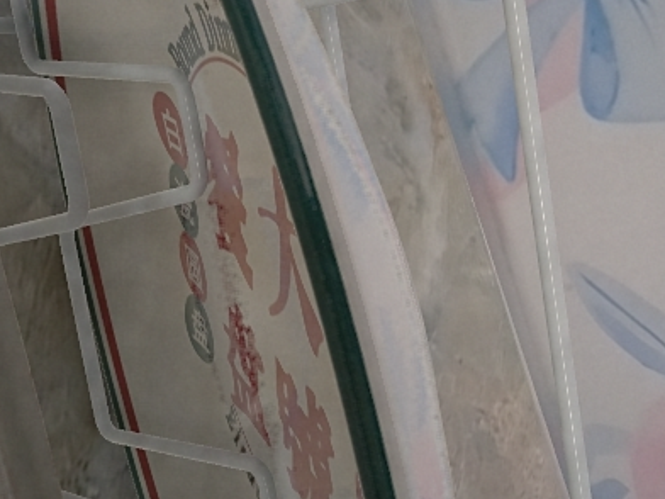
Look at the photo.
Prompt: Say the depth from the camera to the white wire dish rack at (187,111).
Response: ~16.6 centimeters.

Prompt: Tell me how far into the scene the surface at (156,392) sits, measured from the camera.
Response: ~23.2 centimeters.

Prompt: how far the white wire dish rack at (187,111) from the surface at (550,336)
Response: ~10.0 centimeters.

